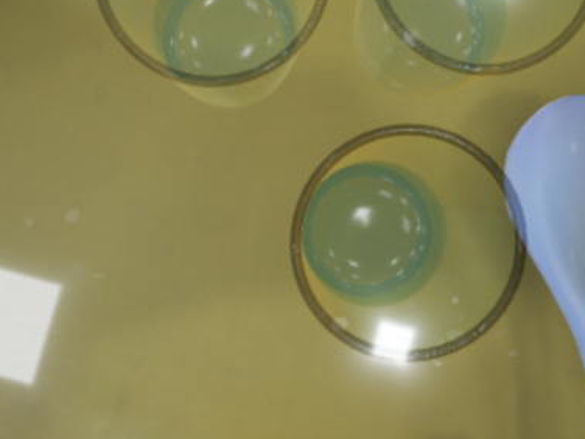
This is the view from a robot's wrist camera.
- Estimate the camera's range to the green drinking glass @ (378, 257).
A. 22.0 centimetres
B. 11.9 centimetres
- A
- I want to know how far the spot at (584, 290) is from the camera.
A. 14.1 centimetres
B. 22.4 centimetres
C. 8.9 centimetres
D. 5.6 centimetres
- B
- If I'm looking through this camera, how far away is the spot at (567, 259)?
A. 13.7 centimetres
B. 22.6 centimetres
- B
